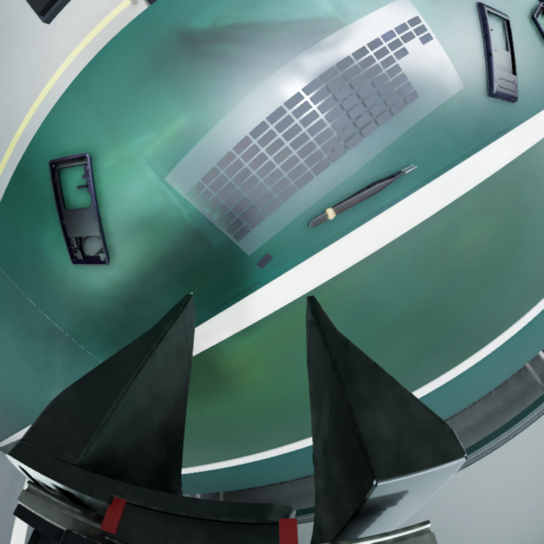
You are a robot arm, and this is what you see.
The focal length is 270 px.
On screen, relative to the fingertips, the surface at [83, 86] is higher.
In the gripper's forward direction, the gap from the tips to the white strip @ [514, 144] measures 17 centimeters.
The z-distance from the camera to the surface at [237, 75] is 19 centimeters.
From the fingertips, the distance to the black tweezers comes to 19 centimeters.
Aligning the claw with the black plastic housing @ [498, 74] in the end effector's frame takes 26 centimeters to the right and 21 centimeters up.
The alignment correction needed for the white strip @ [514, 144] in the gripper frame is 32 centimeters to the right and 14 centimeters up.
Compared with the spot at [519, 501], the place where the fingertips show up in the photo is higher.
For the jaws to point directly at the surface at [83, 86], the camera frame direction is up.
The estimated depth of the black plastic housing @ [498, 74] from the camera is 16 centimeters.
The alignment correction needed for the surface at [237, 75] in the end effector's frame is 2 centimeters to the left and 15 centimeters up.
